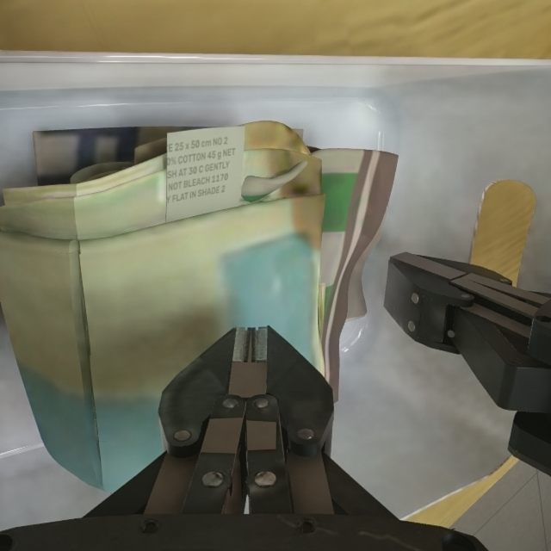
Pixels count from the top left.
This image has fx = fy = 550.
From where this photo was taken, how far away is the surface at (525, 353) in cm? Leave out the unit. 19.8
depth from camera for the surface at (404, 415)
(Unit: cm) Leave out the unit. 31.5
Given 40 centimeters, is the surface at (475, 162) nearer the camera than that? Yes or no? yes
